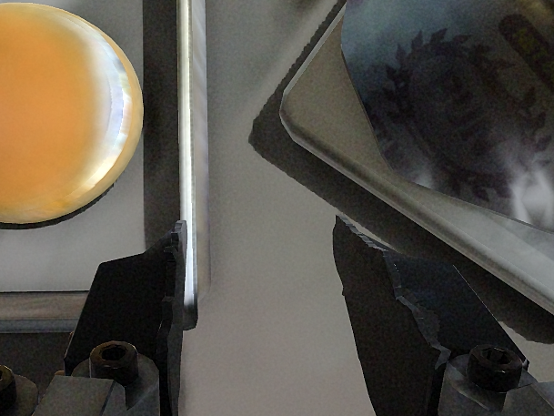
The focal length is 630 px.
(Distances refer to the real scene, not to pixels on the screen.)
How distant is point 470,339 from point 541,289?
0.567 feet

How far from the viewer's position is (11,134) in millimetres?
251

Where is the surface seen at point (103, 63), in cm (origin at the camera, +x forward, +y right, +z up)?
(25.9, -7.4, 6.1)

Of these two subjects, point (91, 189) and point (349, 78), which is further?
point (91, 189)

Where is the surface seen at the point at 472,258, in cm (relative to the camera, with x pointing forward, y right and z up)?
(26.5, 7.9, -2.1)

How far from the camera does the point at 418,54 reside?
228 millimetres

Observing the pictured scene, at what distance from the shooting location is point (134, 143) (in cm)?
27.0

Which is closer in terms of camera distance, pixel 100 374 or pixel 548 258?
pixel 100 374

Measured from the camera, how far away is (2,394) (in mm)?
61

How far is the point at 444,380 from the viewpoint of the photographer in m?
0.07

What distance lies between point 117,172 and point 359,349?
186 mm

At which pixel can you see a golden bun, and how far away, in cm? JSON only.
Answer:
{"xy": [21, 92], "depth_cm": 25.1}

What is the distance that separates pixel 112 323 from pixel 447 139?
0.543 feet

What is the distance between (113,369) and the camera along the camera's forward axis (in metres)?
0.07

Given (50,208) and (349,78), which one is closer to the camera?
(349,78)

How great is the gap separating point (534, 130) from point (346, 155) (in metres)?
0.06

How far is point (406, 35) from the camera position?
0.23 m

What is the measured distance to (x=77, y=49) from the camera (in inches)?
10.11
